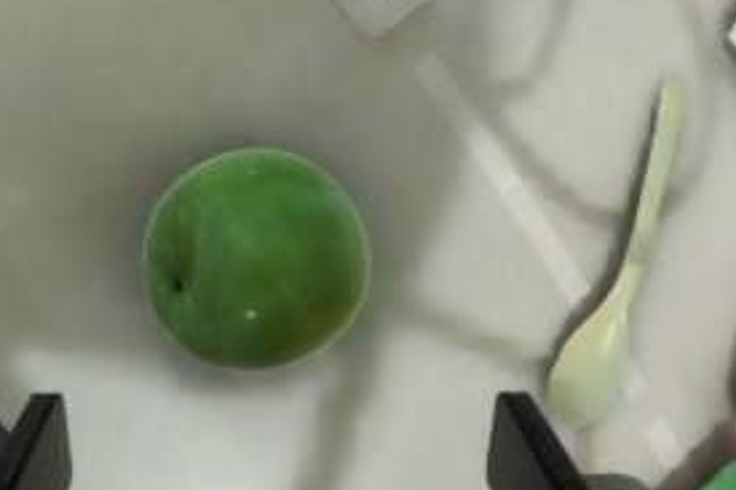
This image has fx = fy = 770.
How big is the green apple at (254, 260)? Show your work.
Actual span ≈ 7.0 cm
Opposite edges: (153, 311), (355, 210)
Apparent span = sqrt((355 - 153)^2 + (311 - 210)^2) = 226 px
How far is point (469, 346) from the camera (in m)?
0.29
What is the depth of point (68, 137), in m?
0.27
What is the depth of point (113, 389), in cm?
28.6
